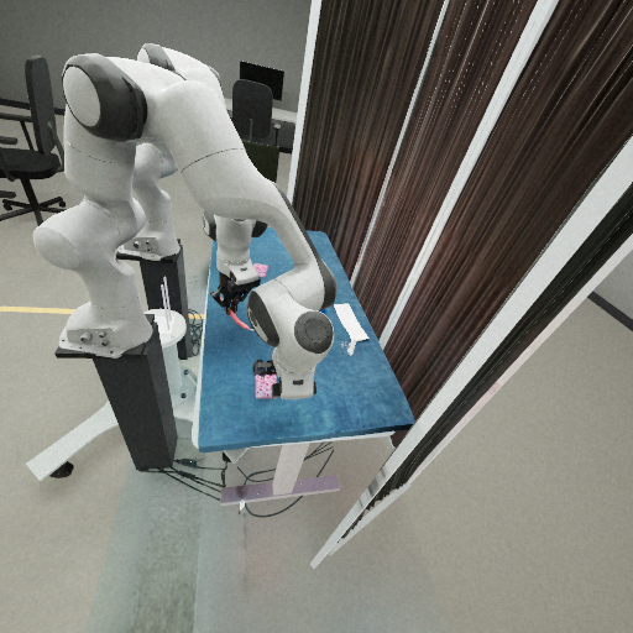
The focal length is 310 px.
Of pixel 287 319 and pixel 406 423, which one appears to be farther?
pixel 406 423

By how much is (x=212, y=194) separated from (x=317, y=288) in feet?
0.758

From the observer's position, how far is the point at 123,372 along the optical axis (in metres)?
0.916

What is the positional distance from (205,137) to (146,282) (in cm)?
101.8

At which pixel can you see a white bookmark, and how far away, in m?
(343, 310), 1.210 m

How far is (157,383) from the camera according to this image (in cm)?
102.4

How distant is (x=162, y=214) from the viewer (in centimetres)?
114.3

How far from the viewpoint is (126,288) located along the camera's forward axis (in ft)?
2.543

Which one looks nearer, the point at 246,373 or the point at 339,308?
the point at 246,373

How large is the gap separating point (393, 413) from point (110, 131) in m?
0.878

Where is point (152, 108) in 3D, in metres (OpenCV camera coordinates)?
(-0.235, -0.299, 0.444)

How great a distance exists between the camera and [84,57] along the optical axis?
40.3 cm

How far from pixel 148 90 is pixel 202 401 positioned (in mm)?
657

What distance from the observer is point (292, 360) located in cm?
53.4

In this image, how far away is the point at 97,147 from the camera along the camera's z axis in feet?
1.754

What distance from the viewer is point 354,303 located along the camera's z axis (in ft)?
4.167

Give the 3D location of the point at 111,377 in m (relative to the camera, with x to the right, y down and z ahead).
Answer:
(-0.610, 0.183, 0.922)
